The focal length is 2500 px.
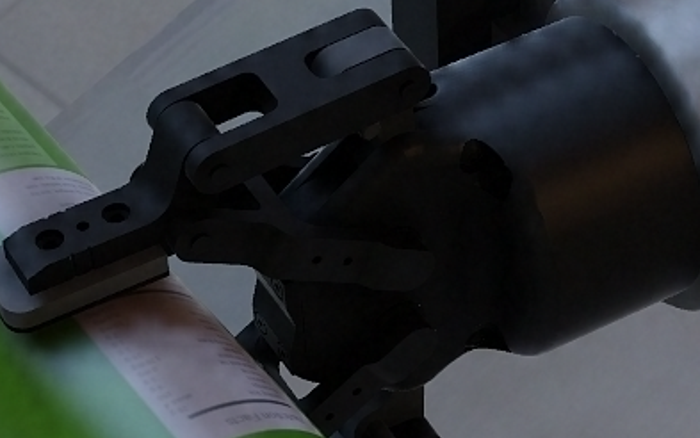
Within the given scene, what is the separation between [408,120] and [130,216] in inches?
2.74

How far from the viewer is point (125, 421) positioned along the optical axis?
53.1 cm

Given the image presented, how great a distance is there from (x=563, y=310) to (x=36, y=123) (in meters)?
0.14

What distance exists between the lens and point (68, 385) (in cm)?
54.1

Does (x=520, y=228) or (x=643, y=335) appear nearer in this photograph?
(x=520, y=228)

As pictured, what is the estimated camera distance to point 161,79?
0.82m

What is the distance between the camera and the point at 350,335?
60.4 cm

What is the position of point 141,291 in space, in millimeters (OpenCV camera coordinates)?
(-46, 16, 562)

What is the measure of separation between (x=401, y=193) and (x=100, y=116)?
9.74 inches

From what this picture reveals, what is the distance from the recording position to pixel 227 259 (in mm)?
564

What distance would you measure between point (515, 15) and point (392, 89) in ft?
0.36

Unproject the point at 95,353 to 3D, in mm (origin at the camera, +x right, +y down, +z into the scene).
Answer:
(-55, 29, 545)

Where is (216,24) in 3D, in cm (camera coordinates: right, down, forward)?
(-4.4, -6.5, 83.3)

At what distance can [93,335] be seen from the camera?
21.58 inches

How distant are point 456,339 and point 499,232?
40mm

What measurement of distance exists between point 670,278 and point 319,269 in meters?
0.09

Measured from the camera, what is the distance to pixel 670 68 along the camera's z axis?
1.950 ft

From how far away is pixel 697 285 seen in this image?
626mm

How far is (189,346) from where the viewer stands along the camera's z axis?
0.55 m
